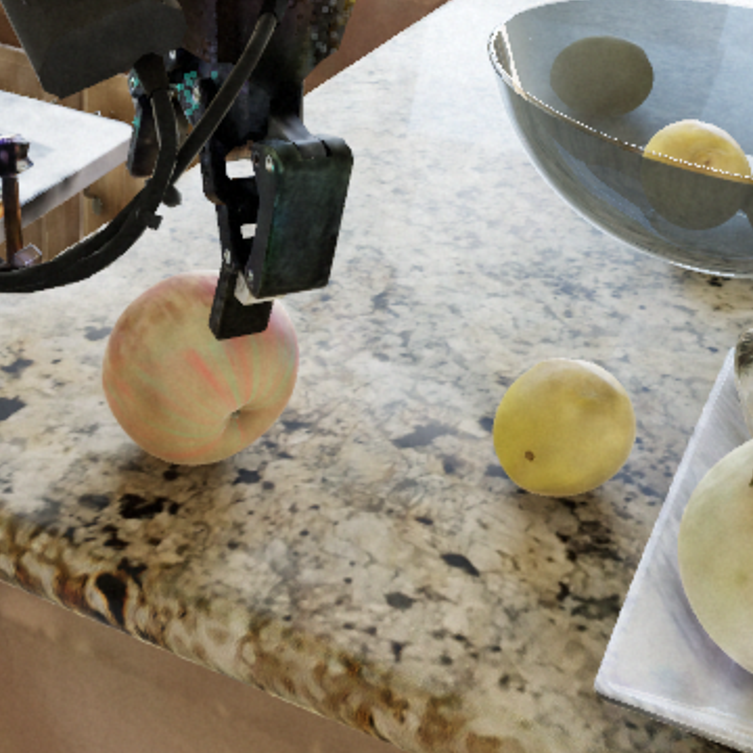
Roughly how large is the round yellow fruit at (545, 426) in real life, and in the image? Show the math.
True size ~ 6.0 cm
Edges: (493, 426), (635, 426)
Size in the image = 635 - 493 = 142 px
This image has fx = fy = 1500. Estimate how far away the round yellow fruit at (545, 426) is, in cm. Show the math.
Depth = focal length * true size / size in the image = 1500 * 6.0 / 142 = 63.4 cm
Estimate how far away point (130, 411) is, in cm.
61.2
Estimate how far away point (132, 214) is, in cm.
40.4
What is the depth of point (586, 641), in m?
0.568
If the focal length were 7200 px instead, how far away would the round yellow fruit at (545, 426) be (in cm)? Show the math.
Depth = focal length * true size / size in the image = 7200 * 6.0 / 142 = 304.2 cm
